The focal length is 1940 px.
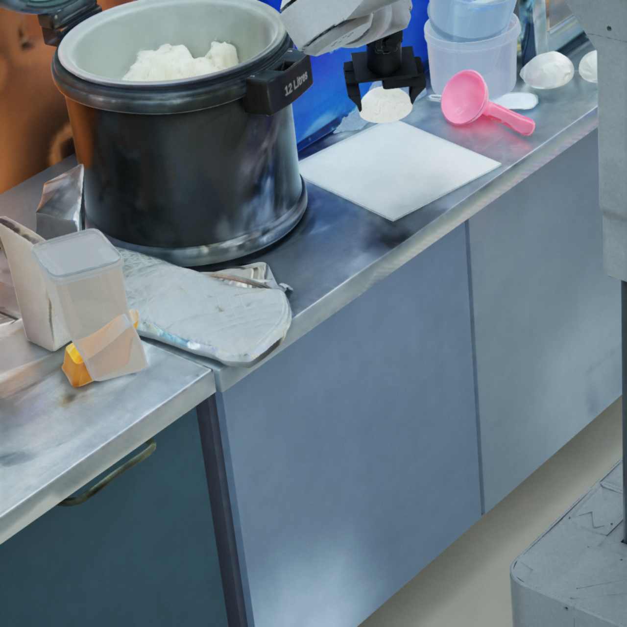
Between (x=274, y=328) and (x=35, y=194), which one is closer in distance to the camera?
(x=274, y=328)

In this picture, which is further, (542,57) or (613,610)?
(542,57)

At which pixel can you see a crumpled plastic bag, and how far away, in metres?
(356, 121), 3.457 metres

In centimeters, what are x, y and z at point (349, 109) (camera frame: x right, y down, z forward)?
(6.5, -36.3, 346.1)

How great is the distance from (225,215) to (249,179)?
0.068m

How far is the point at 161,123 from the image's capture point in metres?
2.935

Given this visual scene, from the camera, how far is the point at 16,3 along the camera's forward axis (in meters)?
3.051

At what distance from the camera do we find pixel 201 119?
9.638 ft

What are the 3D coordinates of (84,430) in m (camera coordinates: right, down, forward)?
(-0.322, 0.164, 2.717)

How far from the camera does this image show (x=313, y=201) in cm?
323.6

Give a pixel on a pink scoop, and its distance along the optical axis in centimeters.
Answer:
(463, 99), 346.1 centimeters

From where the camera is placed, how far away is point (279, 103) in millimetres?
2943

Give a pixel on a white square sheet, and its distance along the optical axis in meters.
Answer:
(360,168), 3.310 meters

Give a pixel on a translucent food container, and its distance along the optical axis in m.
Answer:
(108,332), 2.772 m

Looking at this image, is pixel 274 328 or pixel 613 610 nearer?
pixel 274 328

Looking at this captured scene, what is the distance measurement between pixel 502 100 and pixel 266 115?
0.636 m

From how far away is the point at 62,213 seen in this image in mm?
2950

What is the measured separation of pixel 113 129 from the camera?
296.8 cm

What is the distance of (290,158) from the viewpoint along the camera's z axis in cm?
310.5

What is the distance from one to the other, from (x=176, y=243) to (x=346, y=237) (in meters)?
0.280

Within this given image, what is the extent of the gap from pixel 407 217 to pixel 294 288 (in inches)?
10.61
